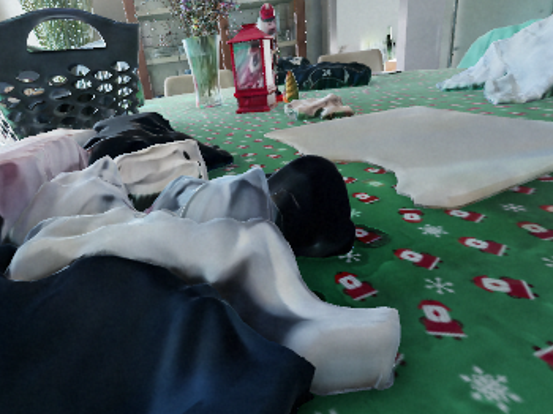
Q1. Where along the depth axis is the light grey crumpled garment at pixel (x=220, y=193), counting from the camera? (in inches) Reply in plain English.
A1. The camera sees the light grey crumpled garment at pixel (x=220, y=193) at a depth of 5.6 inches.

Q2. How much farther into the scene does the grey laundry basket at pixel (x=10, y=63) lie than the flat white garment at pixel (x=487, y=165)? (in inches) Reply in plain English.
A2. The camera's distance to the grey laundry basket at pixel (x=10, y=63) is greater than its distance to the flat white garment at pixel (x=487, y=165) by 5.3 inches.

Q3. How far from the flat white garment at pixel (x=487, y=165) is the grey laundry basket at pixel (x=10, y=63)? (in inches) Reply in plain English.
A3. Between the grey laundry basket at pixel (x=10, y=63) and the flat white garment at pixel (x=487, y=165), the distance is 25.0 inches.

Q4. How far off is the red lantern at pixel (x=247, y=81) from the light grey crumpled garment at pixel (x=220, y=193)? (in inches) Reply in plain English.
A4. Measured in 3D, the distance from the light grey crumpled garment at pixel (x=220, y=193) to the red lantern at pixel (x=247, y=81) is 25.0 inches.

